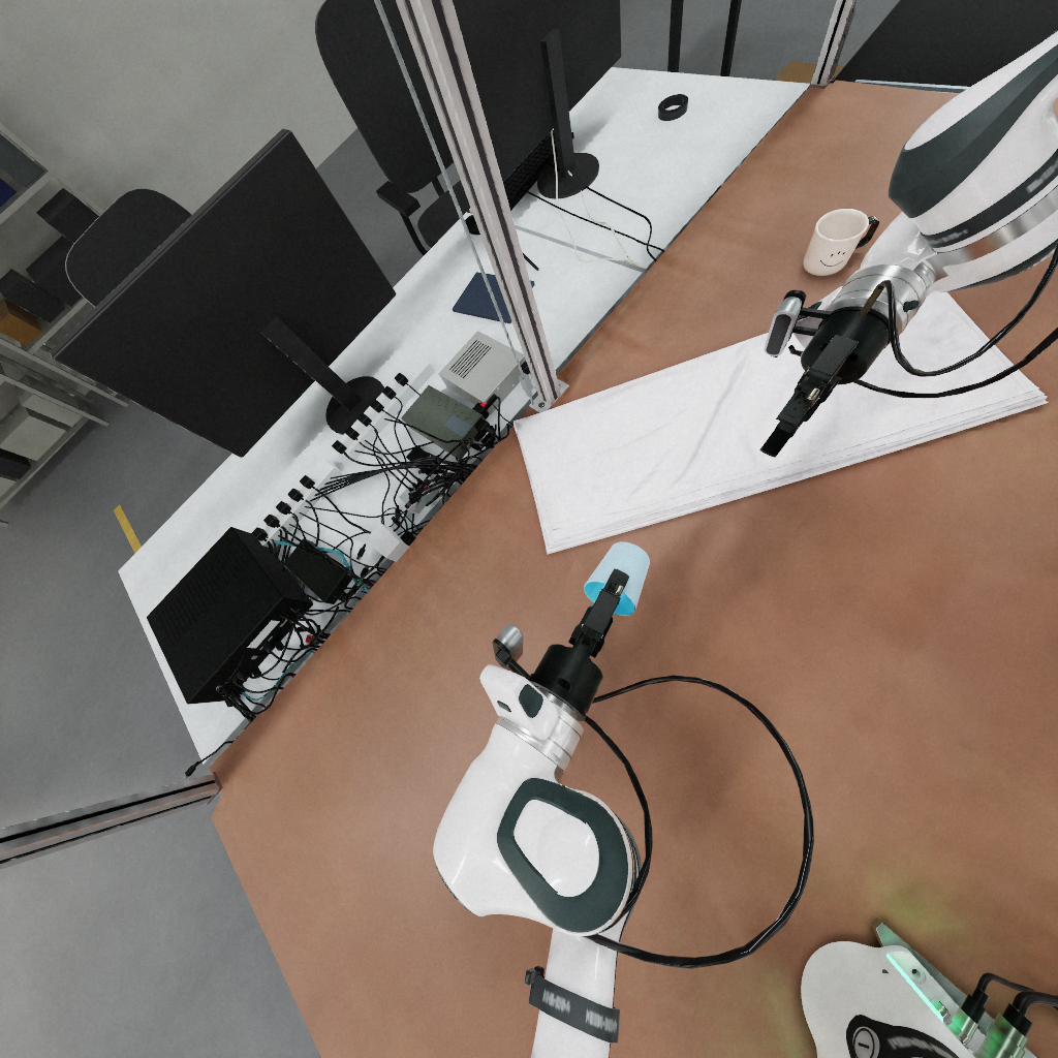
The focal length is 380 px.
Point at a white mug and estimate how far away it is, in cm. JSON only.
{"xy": [834, 243], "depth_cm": 77.7}
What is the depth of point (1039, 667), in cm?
54.7
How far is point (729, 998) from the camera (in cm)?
51.9
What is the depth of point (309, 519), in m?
1.016
